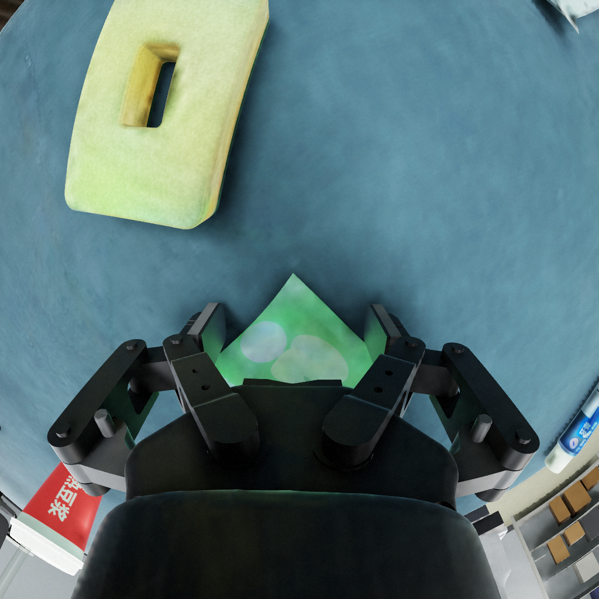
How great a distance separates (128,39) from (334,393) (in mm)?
155

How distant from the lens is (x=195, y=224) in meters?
0.10

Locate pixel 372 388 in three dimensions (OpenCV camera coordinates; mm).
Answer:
(20, 24, 75)

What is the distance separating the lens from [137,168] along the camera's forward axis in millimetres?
93

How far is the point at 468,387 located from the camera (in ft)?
0.27

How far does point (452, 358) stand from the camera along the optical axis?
0.10 metres

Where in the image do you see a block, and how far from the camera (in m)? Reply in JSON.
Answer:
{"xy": [150, 174], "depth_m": 0.094}

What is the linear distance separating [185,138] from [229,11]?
5.5 centimetres

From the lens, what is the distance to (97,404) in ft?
0.23

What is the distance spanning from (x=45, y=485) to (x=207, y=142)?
310 mm

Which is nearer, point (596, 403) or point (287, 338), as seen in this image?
point (287, 338)

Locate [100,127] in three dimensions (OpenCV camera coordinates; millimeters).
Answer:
(-80, -69, 84)

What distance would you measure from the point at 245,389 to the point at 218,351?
0.06 m

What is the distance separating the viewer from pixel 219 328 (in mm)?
140

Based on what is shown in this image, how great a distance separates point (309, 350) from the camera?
0.15 m

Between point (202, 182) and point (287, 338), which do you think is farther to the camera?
point (287, 338)

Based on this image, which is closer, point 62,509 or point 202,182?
point 202,182

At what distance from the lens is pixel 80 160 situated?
0.09 meters
